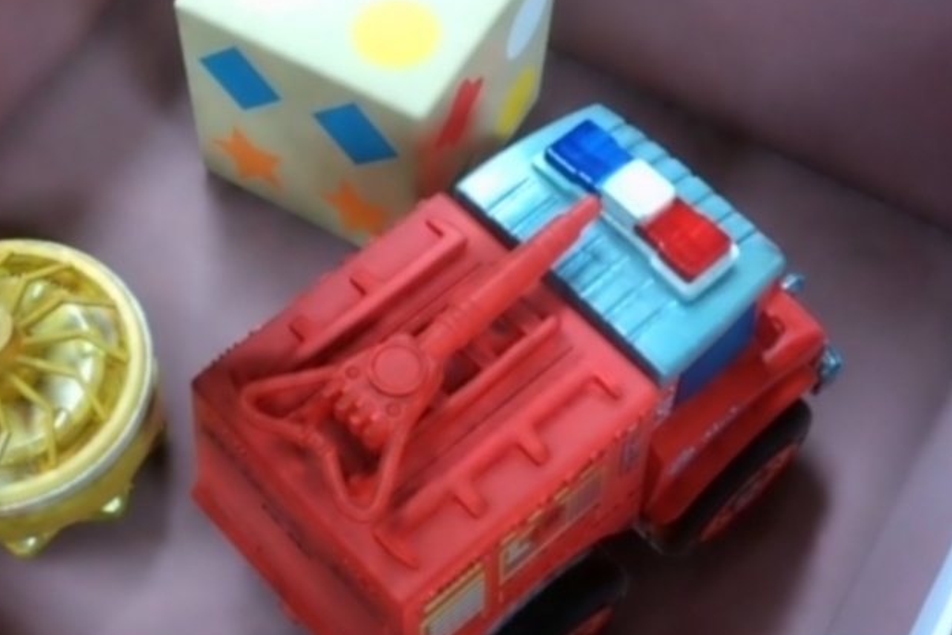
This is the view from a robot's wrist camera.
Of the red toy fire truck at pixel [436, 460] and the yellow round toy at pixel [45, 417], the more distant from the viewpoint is the yellow round toy.
